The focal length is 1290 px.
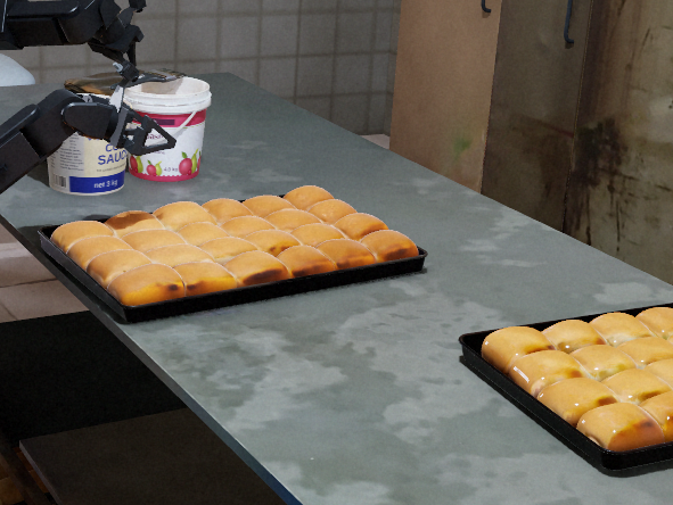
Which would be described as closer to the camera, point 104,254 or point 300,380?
point 300,380

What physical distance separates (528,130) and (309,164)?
36.37 inches

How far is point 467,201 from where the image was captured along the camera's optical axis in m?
2.65

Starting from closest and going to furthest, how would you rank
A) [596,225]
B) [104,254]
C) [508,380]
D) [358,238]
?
[508,380] < [104,254] < [358,238] < [596,225]

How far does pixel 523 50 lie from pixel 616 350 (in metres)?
1.80

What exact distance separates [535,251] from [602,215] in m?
0.97

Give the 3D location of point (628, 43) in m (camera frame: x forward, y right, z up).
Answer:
(3.155, 0.710, 0.509)

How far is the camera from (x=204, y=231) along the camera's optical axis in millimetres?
2226

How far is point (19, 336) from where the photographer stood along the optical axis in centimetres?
331.6

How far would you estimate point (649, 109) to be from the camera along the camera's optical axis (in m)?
3.14

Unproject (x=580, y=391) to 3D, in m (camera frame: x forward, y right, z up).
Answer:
(1.724, 0.324, -0.186)

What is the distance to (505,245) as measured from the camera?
7.927ft

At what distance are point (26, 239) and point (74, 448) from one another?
26.42 inches

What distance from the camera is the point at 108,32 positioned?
2.54m

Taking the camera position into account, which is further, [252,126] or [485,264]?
[252,126]

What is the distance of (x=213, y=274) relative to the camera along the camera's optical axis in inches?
80.58

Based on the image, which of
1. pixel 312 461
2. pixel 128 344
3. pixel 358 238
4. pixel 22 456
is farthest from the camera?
pixel 22 456

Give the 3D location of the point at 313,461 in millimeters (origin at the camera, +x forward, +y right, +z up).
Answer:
(1606, -28, -260)

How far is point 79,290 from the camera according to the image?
2077mm

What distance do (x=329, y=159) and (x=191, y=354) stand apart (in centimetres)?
108.0

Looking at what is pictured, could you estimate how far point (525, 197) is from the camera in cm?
358.0

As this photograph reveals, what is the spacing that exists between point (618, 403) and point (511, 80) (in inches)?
78.69

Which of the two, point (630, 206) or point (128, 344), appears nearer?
point (128, 344)
